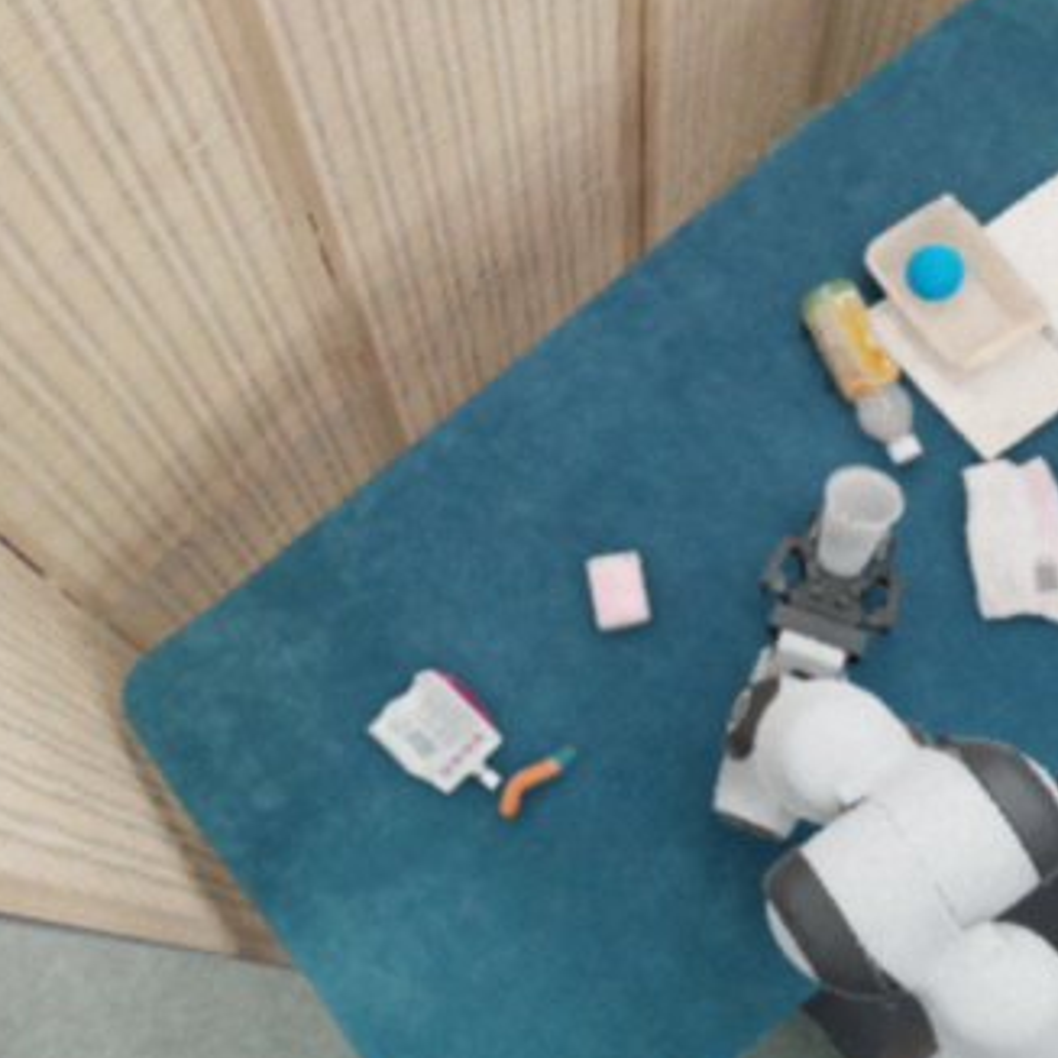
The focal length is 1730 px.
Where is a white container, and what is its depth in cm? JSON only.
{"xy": [862, 516], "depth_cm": 179.7}
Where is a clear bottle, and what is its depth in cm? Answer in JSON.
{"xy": [868, 370], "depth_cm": 186.5}
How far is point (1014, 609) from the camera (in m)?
1.81
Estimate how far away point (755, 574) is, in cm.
187.4
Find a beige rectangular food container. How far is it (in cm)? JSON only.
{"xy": [959, 325], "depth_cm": 191.8}
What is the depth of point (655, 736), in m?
1.83
